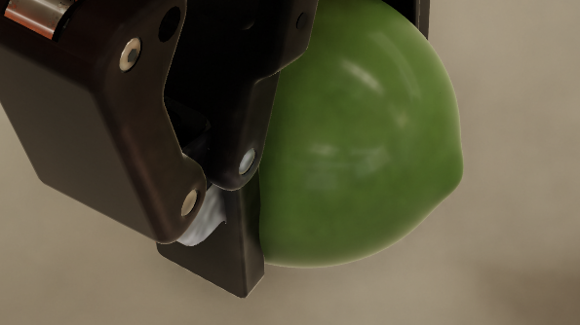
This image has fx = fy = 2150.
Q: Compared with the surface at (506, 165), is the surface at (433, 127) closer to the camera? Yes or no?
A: yes
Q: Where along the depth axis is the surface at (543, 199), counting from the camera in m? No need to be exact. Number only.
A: 0.46
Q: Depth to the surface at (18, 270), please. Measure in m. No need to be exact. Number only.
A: 0.45
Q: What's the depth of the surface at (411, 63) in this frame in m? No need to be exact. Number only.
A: 0.40
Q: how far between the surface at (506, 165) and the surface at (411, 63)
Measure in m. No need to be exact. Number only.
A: 0.08
